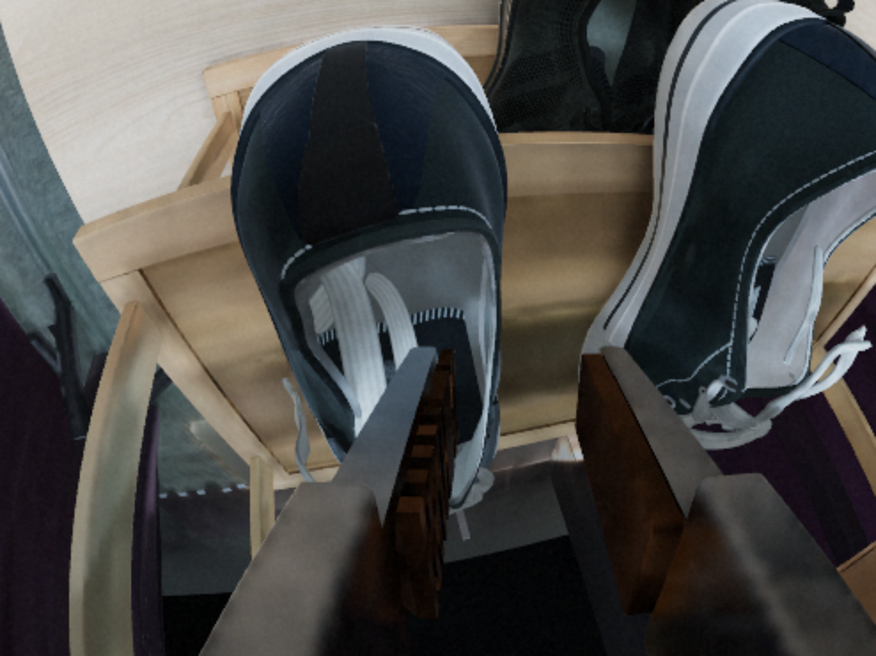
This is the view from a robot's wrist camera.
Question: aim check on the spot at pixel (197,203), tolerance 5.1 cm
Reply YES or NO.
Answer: NO.

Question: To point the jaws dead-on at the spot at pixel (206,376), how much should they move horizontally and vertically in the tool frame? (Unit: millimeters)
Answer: Left by 137 mm, down by 42 mm.

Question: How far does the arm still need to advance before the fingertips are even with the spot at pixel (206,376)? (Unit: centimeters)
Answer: Roughly 9.7 cm.

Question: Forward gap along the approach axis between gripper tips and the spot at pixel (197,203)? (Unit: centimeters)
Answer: Roughly 6.2 cm.

